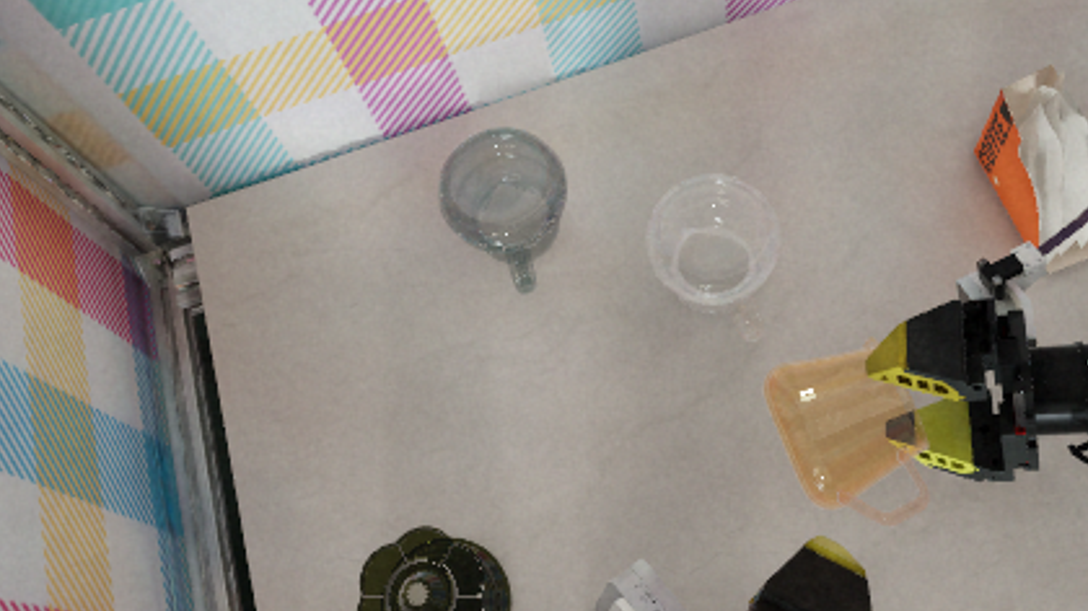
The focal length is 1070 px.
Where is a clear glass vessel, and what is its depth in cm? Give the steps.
Location: (692, 252)
Endpoints: (645, 239), (774, 265)
Size in pixels = sqrt((774 - 645)^2 + (265 - 239)^2) = 132 px
Actual size ≈ 10.4 cm
Depth = focal length * actual size / size in pixels = 1070 * 10.4 / 132 = 84.3 cm
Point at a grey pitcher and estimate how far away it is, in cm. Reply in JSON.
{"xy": [509, 190], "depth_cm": 88.0}
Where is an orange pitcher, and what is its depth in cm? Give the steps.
Location: (812, 397)
Endpoints: (820, 357), (890, 525)
Size in pixels = sqrt((890 - 820)^2 + (525 - 357)^2) = 182 px
Actual size ≈ 11.5 cm
Depth = focal length * actual size / size in pixels = 1070 * 11.5 / 182 = 67.6 cm
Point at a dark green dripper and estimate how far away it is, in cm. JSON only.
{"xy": [475, 609], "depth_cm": 77.6}
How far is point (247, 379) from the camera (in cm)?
94.3
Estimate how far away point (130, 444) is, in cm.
91.7
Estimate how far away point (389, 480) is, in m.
0.895
